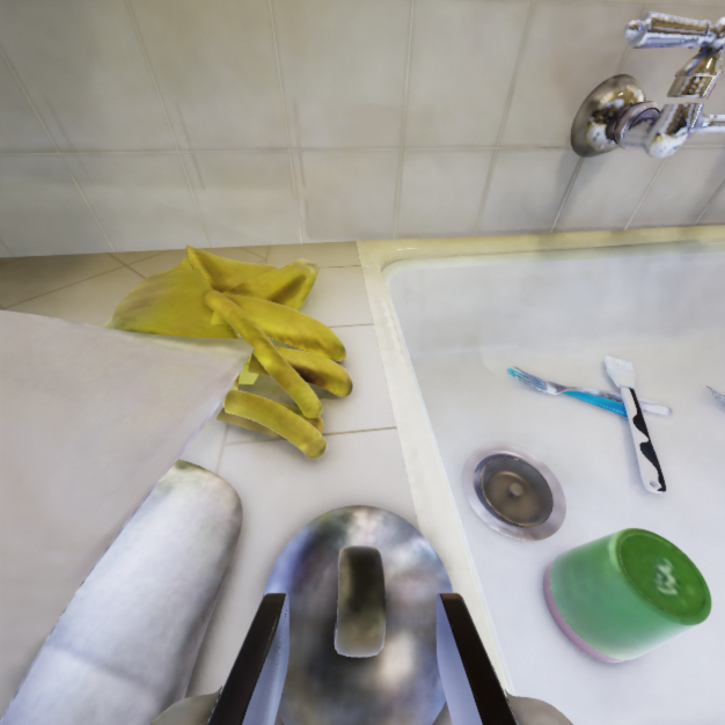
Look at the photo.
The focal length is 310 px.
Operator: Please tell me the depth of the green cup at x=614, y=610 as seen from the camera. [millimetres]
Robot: 216
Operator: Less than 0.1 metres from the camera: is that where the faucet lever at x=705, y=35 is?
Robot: No
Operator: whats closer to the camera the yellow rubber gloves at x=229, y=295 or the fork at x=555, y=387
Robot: yellow rubber gloves
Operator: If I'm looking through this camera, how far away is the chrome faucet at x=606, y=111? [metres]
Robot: 0.318
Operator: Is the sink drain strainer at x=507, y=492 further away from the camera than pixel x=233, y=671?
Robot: Yes
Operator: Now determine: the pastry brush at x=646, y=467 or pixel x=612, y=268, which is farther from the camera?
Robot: pixel x=612, y=268
